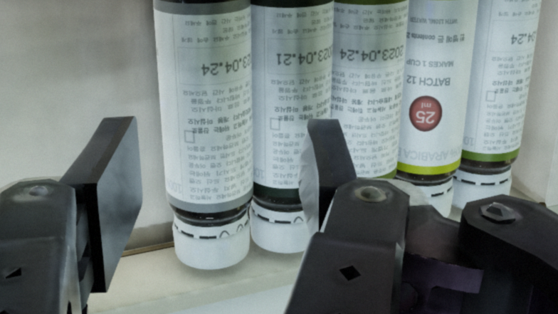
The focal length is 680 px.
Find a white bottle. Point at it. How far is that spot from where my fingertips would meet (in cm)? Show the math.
Where the fingertips would meet: at (218, 156), depth ~ 15.2 cm
White bottle: at (223, 132), depth ~ 17.0 cm
Forward = object depth - fingertip depth = 17.0 - 15.2 = 1.8 cm
Right of the fingertips ~ 0.0 cm
Down from the fingertips ~ -0.5 cm
Distance = sqrt(forward**2 + right**2 + down**2) = sqrt(1.8**2 + 0.0**2 + (-0.5)**2) = 1.9 cm
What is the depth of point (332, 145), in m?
0.131
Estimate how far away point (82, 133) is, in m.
0.182
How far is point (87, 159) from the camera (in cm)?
12.6
